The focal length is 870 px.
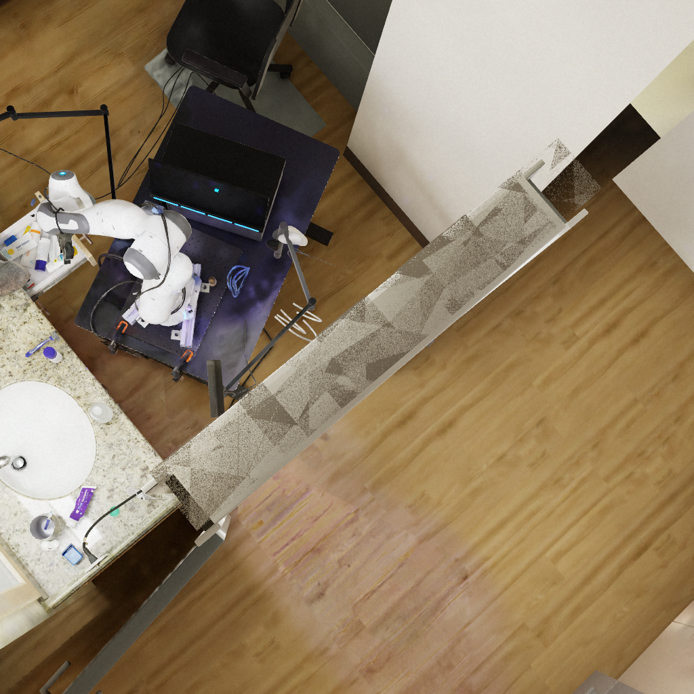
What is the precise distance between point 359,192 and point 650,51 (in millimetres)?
2133

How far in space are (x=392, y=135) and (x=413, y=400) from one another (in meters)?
1.176

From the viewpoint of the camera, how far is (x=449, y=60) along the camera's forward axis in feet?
9.146

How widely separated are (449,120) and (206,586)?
214.4 centimetres

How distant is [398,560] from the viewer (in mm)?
3811

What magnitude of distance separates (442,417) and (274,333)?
0.851 metres

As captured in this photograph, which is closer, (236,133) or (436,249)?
(436,249)

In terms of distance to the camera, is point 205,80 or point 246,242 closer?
point 246,242

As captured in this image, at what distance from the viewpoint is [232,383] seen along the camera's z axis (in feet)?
9.072

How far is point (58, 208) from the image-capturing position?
8.546 ft

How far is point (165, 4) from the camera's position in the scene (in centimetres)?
410.9

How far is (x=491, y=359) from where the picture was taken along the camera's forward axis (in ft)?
13.174

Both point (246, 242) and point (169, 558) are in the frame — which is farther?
point (169, 558)

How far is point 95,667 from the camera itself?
5.598ft

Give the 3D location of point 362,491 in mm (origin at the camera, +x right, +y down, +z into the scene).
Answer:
(70, 635, 3842)

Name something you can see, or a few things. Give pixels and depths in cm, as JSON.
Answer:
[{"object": "black electronic equipment", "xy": [200, 180], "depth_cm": 290.8}, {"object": "office chair", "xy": [234, 61], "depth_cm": 359.3}]

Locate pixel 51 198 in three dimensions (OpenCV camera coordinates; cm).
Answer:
(-91.7, -46.1, 269.9)

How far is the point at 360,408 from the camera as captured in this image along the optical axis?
3903 mm
